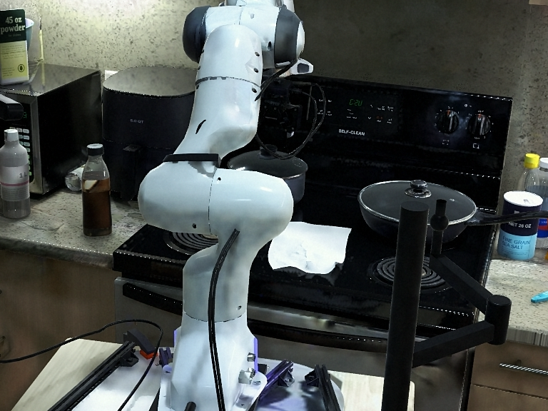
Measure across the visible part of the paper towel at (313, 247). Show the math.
True size ≈ 16.5 cm
Edges: (271, 243), (345, 251)
Size in the image = √((345 - 271)² + (251 - 243)²) = 74 px
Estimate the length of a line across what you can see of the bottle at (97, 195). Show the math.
True size ≈ 6.5 cm
Edges: (82, 196), (110, 195)
Size in the image = √((110 - 82)² + (196 - 195)²) = 28 px
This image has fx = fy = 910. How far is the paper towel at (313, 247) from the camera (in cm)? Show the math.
Distance = focal length · true size / size in the image = 910 · 16.5 / 74 = 202.9 cm
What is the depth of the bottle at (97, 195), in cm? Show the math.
Distance = focal length · true size / size in the image = 910 · 6.5 / 28 = 211.2 cm
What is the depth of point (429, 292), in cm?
181.6
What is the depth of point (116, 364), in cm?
167.1
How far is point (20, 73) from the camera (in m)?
2.329
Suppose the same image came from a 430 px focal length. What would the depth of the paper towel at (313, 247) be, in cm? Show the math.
Distance = focal length · true size / size in the image = 430 · 16.5 / 74 = 95.9 cm
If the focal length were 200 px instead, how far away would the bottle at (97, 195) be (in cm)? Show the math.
Distance = focal length · true size / size in the image = 200 · 6.5 / 28 = 46.4 cm
